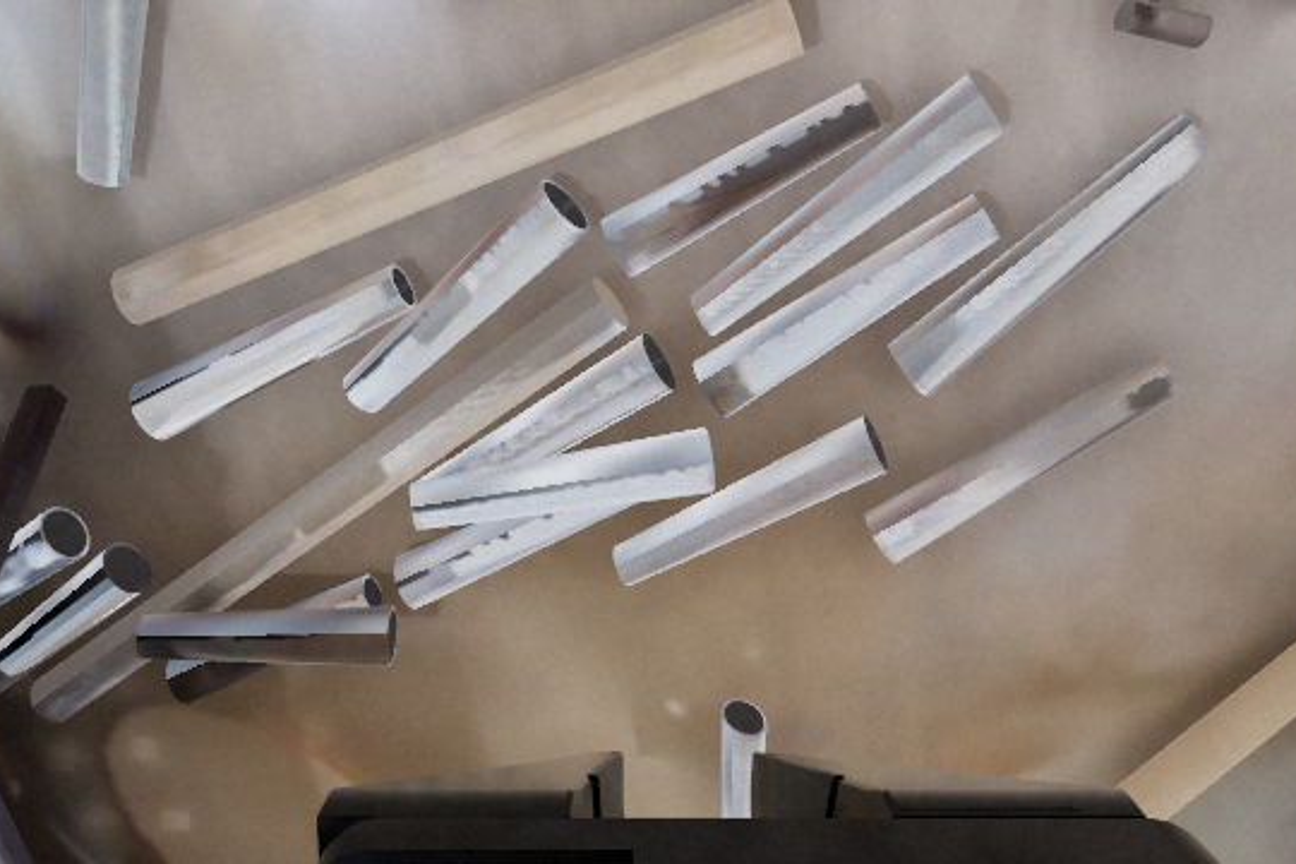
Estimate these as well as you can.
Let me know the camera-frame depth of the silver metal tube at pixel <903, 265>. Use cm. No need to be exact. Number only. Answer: 14
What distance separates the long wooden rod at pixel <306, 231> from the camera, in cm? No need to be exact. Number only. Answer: 14
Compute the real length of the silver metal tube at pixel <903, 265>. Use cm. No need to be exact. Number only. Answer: 4
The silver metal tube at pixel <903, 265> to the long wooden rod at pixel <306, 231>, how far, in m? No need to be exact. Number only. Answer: 0.07
